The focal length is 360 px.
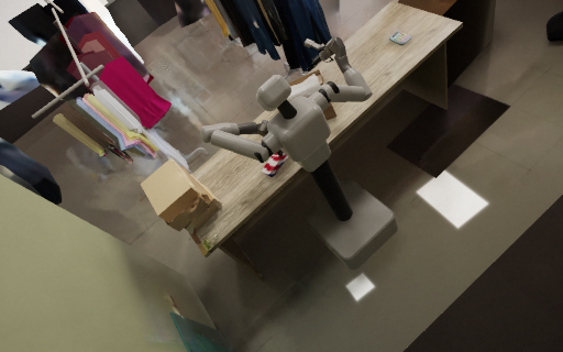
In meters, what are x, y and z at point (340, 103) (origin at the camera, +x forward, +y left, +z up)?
(2.316, -0.381, 0.467)

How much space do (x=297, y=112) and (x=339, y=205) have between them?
0.84m

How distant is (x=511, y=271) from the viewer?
7.263 ft

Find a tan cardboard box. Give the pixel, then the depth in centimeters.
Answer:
(163, 195), 201.4 centimeters

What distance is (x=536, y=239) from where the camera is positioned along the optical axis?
225.7 centimetres

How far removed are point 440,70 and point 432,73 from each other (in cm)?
9.3

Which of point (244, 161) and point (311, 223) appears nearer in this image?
point (244, 161)

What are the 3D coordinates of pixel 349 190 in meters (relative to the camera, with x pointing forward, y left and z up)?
(2.642, -0.500, -0.110)

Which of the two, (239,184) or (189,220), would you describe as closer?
(189,220)

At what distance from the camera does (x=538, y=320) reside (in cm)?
203.7

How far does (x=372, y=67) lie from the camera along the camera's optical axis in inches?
93.89

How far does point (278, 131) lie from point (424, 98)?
195.0cm

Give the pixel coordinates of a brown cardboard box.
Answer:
(177, 226)

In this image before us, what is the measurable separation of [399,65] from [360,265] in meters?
1.37

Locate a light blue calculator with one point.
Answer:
[398,40]

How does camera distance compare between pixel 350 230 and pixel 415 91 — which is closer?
pixel 350 230

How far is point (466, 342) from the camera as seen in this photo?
2.11 meters

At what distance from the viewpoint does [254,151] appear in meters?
1.75

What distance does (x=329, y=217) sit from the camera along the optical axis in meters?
2.58

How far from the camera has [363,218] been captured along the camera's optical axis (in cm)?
248.0
